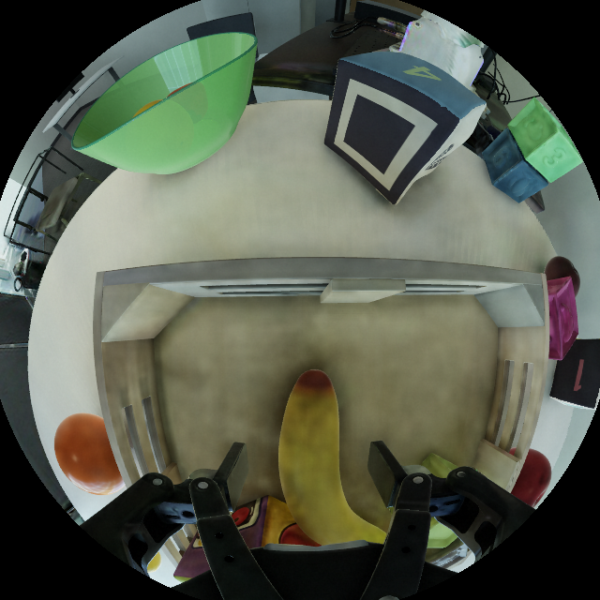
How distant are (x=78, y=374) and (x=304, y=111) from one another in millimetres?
340

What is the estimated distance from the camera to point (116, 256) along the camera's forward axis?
13.8 centimetres

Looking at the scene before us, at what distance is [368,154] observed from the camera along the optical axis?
0.114m

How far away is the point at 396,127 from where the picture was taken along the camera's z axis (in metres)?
0.084

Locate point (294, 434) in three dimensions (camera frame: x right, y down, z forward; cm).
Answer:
(-0.2, 6.5, 9.2)

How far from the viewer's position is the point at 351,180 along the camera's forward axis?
0.143 meters

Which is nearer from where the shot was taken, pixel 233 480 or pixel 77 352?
pixel 233 480

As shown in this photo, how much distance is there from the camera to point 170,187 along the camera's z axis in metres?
0.144

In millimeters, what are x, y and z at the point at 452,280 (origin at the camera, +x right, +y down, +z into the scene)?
(68, -9, 80)

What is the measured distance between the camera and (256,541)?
0.067 metres

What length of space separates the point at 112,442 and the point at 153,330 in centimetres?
7.6

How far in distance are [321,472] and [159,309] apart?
0.122 m

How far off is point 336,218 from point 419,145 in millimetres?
74

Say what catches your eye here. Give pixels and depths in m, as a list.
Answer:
- yellow banana [302,443]: 0.088 m
- patterned cube [383,124]: 0.088 m
- green bowl [209,104]: 0.079 m

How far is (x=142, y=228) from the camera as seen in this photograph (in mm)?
140

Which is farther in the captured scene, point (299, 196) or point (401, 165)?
point (299, 196)

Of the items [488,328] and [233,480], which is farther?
[488,328]

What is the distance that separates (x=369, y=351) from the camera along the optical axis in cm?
12.5
